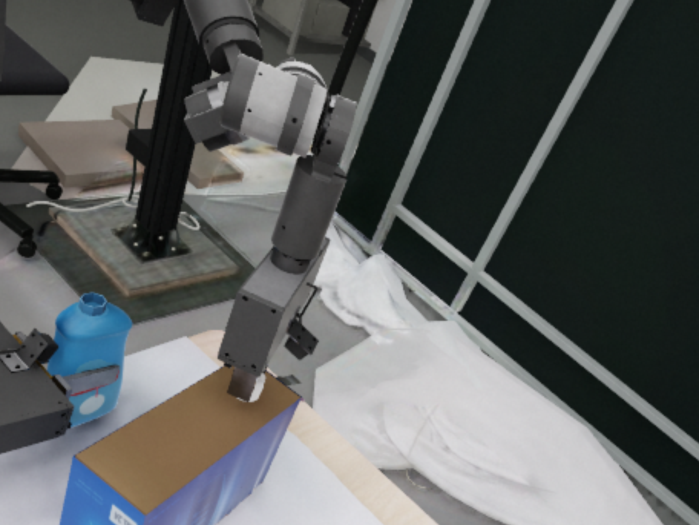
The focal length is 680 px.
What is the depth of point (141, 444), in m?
0.67
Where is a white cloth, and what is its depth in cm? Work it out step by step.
Pixel: (449, 444)
Opposite edges: (329, 361), (652, 511)
Apparent size = √((652 − 329)² + (511 − 361)²) = 356 px
Actual size ≈ 114.2 cm
Distance from the camera = focal length × actual size ÷ apparent size = 680 × 114.2 ÷ 356 = 218.1 cm
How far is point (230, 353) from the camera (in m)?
0.63
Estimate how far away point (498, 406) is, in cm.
219.1
